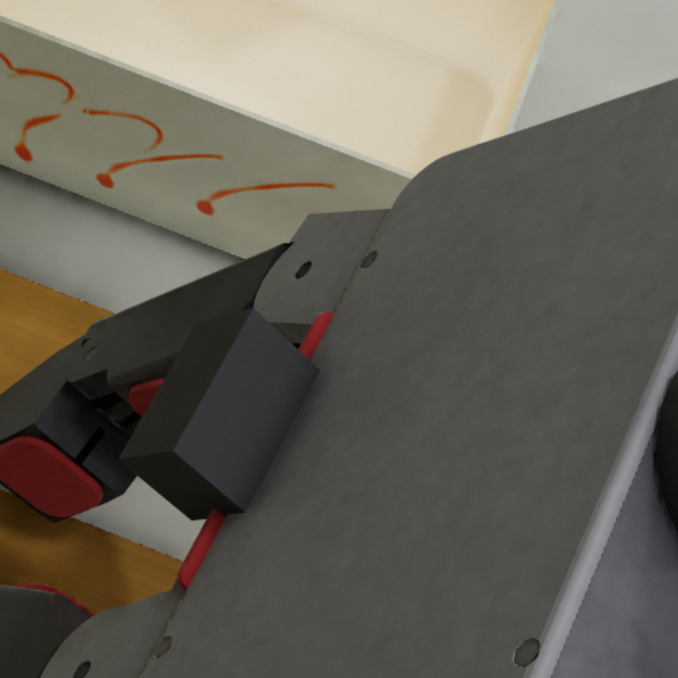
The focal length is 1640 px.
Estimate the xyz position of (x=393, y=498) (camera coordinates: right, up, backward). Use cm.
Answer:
(1.1, -3.1, -32.1)

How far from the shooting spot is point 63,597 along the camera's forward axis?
406 millimetres

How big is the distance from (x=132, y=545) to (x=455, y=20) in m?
0.240

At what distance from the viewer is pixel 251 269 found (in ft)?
1.470

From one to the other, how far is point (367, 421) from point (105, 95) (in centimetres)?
23.4

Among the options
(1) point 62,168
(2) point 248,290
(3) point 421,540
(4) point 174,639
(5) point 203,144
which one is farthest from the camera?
(1) point 62,168

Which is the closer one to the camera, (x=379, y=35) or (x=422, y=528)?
(x=422, y=528)

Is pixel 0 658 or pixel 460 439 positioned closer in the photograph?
pixel 460 439

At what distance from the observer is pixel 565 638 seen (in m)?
0.265

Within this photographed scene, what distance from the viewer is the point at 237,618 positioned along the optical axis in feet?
1.086

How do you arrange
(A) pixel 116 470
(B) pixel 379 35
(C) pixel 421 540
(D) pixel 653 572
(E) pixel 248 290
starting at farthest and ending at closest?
(B) pixel 379 35, (A) pixel 116 470, (E) pixel 248 290, (C) pixel 421 540, (D) pixel 653 572

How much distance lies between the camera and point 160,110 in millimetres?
540

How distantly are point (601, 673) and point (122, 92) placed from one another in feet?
1.057

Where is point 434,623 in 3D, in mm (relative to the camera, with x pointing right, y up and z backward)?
(17, -50, -286)

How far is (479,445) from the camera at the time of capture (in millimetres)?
313

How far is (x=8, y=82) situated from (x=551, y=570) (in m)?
0.344

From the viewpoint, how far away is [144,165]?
575mm

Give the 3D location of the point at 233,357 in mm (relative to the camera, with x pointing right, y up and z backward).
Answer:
(-23, -4, -362)

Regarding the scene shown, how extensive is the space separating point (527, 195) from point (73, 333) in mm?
257

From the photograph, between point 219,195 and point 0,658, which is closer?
point 0,658

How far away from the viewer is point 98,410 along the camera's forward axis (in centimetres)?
49.7

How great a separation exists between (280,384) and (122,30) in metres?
0.314

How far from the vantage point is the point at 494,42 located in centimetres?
64.2
